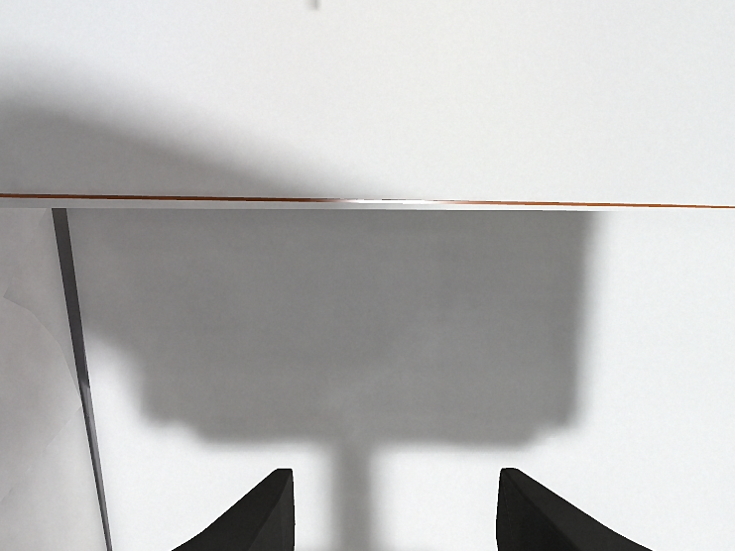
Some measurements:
- How far into the scene is point (689, 535), counting from the camera? Give it in cm. A rough figure will do. Return JSON.
- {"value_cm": 17}
- Could you figure out which of point (44, 476) and point (429, 510) is farther away? Return JSON.
- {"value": "point (429, 510)"}
- Is point (190, 370) or point (141, 15) the nearer one? Return JSON.
- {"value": "point (141, 15)"}
